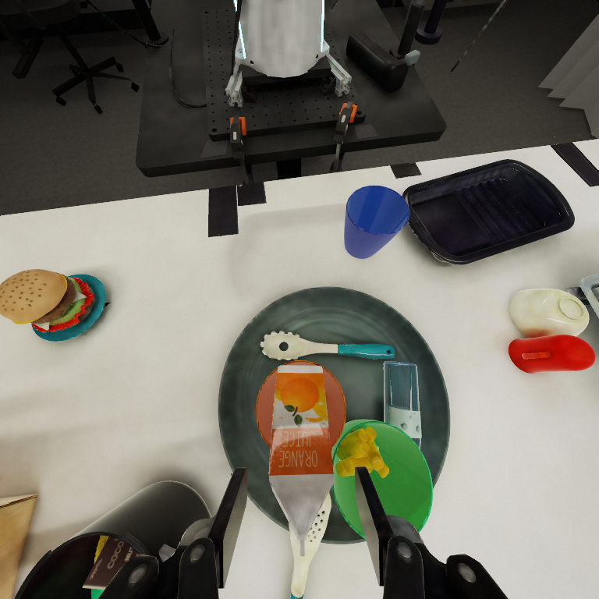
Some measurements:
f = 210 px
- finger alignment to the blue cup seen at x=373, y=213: Right 4 inches; up 9 inches
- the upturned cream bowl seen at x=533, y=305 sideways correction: Right 12 inches
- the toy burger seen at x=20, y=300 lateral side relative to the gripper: Left
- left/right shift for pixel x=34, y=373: Left 14 inches
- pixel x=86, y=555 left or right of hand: Left
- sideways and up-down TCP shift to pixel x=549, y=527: Right 10 inches; down 5 inches
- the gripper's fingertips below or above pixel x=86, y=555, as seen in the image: Above
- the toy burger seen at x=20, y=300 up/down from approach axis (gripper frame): Up 4 inches
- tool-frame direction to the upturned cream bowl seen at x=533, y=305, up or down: Up
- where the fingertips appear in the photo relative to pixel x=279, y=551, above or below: Above
